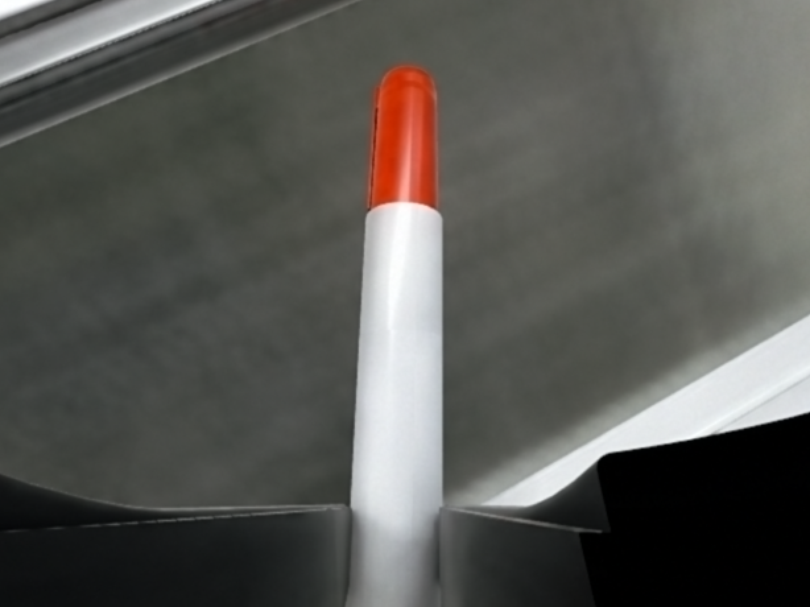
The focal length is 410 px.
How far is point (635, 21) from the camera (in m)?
0.441
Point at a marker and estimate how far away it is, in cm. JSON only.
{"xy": [408, 577], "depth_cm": 7.1}
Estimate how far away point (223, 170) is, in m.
0.385
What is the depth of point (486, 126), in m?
0.428
